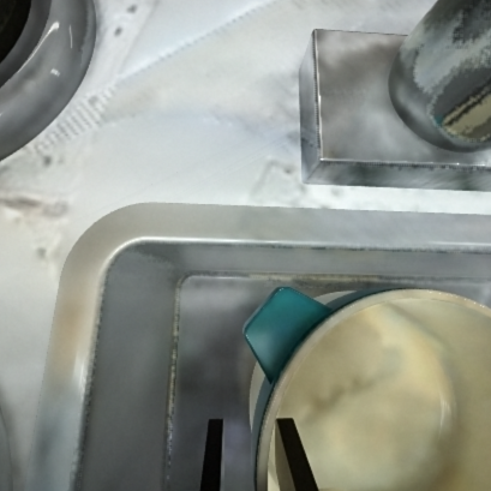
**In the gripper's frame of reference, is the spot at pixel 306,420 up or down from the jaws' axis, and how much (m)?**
Down by 0.016m

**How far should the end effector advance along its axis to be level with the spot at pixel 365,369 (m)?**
0.039m

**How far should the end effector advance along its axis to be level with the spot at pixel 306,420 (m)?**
0.031m

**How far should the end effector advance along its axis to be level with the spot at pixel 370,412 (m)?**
0.034m

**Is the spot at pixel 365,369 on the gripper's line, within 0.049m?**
Nope

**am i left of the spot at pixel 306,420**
Yep

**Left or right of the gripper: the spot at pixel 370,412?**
Right

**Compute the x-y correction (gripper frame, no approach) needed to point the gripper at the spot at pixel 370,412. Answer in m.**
Right by 0.069m, down by 0.014m

